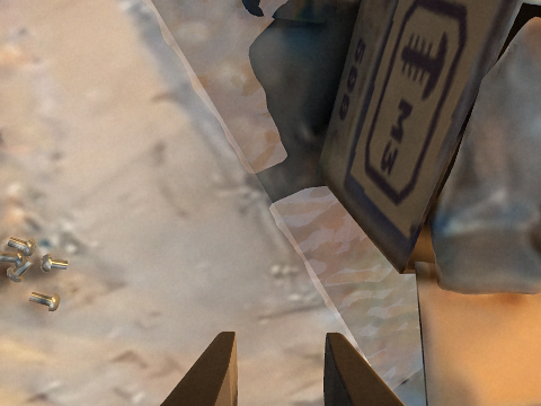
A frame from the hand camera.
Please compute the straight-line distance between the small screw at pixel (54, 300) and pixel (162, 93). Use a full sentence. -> The distance from the small screw at pixel (54, 300) to pixel (162, 93) is 6.5 cm.
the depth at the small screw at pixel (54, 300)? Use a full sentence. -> The camera depth at the small screw at pixel (54, 300) is 16.6 cm.
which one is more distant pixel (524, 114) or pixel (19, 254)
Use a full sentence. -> Comparing pixel (524, 114) with pixel (19, 254), the object at greater depth is pixel (19, 254).
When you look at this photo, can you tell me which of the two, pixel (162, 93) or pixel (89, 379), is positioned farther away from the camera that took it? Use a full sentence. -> Of pixel (162, 93) and pixel (89, 379), the camera is farther from pixel (89, 379).
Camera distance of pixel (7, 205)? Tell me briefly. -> In camera coordinates, pixel (7, 205) has a depth of 15.8 cm.
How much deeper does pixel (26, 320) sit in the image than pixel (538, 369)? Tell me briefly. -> The range offset of pixel (26, 320) beyond pixel (538, 369) is 4.2 cm.
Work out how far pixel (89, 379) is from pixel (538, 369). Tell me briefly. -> distance from pixel (89, 379) to pixel (538, 369) is roughly 13.0 cm
